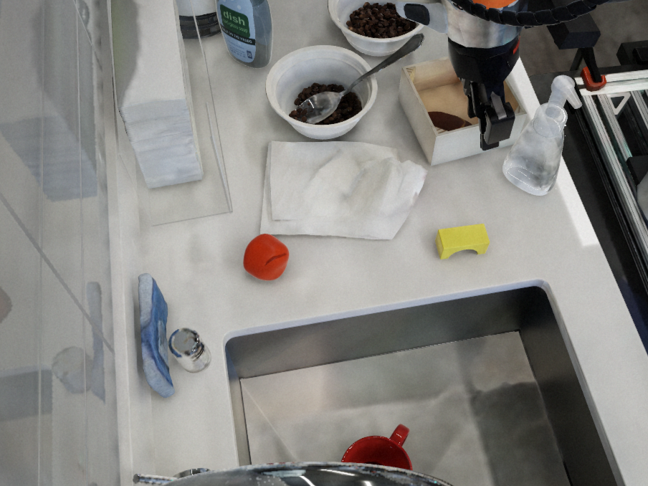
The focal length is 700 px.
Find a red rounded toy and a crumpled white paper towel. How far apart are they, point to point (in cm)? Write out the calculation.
Red rounded toy: pixel (267, 265), depth: about 85.3 cm
Crumpled white paper towel: pixel (302, 178), depth: about 95.6 cm
Gap in the image plane: about 12.7 cm
Depth gap = 95.6 - 85.3 = 10.3 cm
Total distance = sqrt(gap in the image plane^2 + depth gap^2) = sqrt(12.7^2 + 10.3^2) = 16.4 cm
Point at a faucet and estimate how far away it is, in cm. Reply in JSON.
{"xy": [324, 478], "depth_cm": 39.3}
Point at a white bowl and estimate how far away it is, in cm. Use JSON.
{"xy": [292, 78], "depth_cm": 102.2}
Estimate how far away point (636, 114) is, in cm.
104.0
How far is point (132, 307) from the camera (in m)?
0.800
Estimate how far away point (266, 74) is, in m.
1.058
